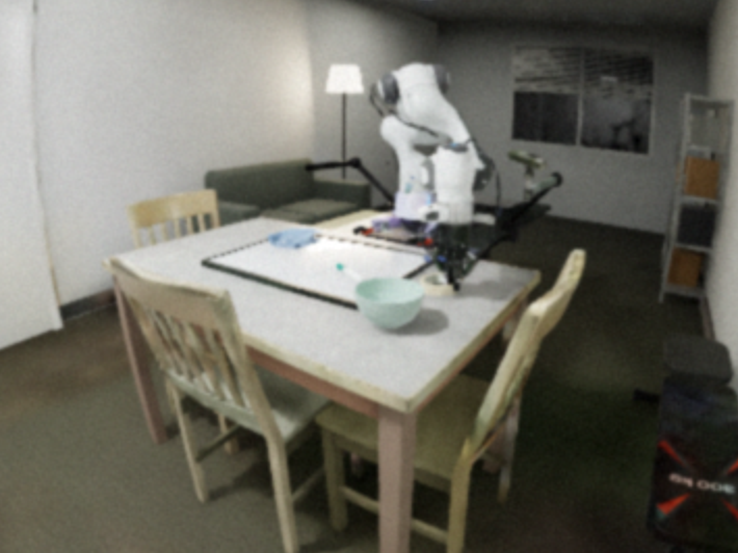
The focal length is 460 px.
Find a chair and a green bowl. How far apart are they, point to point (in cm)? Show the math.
Chair: pixel (439, 462), depth ≈ 97.6 cm
Green bowl: pixel (383, 294), depth ≈ 105.0 cm
Difference across the image ≈ 40.3 cm
Depth difference = 105.0 − 97.6 = 7.4 cm
Total distance = √(difference across the image² + depth difference²) = √(40.3² + 7.4²) = 41.0 cm
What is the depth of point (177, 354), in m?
1.027
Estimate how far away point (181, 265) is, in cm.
132.2
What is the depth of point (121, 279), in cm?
97.5
